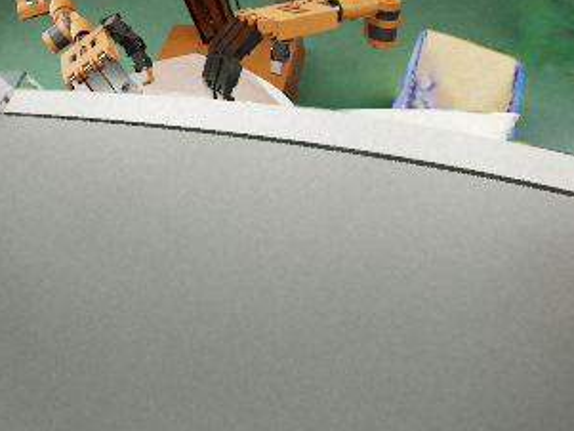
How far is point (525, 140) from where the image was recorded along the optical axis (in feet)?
5.328

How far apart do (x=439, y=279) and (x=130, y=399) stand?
258 mm

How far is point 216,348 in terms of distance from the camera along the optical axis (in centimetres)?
31.9

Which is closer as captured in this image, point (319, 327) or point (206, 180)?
point (319, 327)

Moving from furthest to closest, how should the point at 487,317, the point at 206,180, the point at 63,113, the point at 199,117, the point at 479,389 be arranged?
the point at 63,113 > the point at 199,117 > the point at 206,180 > the point at 487,317 > the point at 479,389

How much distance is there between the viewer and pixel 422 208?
345mm

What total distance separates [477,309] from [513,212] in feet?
0.287

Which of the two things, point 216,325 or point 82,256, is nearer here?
point 216,325

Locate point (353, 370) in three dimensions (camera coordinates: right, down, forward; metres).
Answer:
(0.052, 0.111, 0.301)

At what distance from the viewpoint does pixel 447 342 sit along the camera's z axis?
0.300 m

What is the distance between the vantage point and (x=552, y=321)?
0.959 feet

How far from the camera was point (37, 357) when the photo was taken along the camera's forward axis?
1.080 ft

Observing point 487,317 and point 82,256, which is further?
point 82,256

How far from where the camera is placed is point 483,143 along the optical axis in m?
0.361

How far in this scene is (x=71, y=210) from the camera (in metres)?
0.390

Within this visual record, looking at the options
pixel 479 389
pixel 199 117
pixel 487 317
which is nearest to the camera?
pixel 479 389

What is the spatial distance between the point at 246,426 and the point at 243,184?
0.659ft

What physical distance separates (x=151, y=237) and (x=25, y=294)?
0.470ft

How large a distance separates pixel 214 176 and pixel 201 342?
0.484 feet

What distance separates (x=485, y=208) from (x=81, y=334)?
0.359 meters

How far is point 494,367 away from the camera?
0.940 feet

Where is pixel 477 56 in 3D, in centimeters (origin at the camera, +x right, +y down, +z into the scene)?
(62.8, -48.3, 123.2)

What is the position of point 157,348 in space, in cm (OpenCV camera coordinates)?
(-10.0, 10.7, 32.4)
